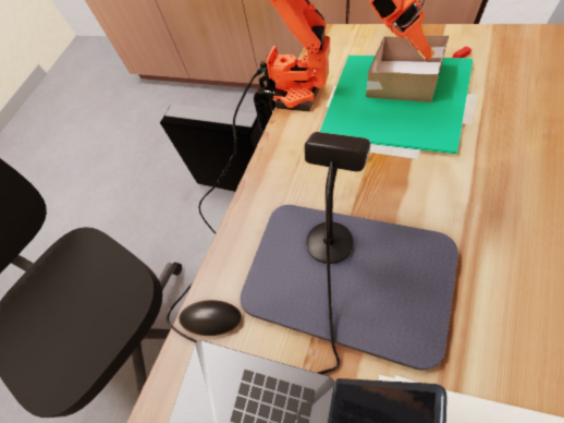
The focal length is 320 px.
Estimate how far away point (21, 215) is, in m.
0.910
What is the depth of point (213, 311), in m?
0.517
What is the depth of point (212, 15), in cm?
148.0
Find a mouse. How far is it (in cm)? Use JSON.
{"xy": [227, 319], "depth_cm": 51.3}
